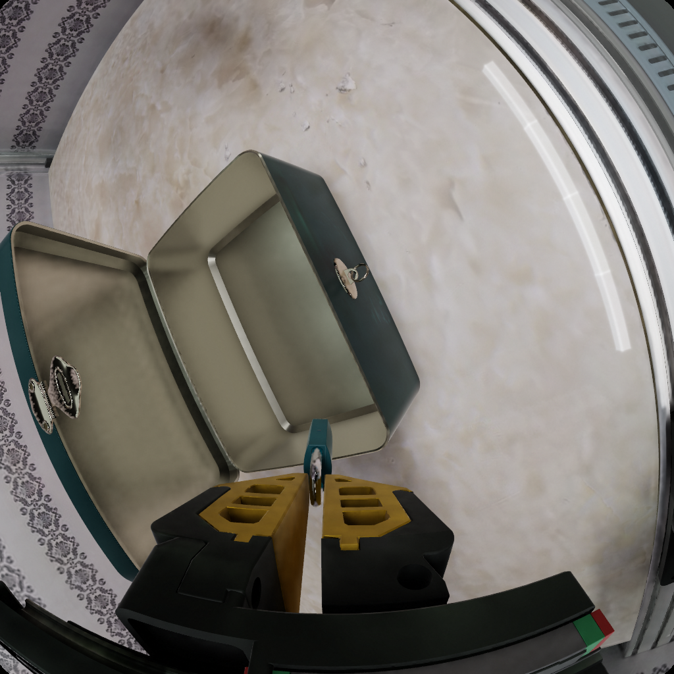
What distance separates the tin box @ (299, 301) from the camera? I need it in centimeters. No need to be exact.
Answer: around 23 centimeters
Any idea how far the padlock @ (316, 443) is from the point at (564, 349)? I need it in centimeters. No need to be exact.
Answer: around 15 centimeters
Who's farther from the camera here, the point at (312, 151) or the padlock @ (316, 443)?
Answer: the point at (312, 151)
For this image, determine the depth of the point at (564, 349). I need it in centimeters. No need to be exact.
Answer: around 16 centimeters
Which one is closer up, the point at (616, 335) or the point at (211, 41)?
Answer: the point at (616, 335)
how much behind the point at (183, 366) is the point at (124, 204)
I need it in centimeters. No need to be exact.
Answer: around 10 centimeters
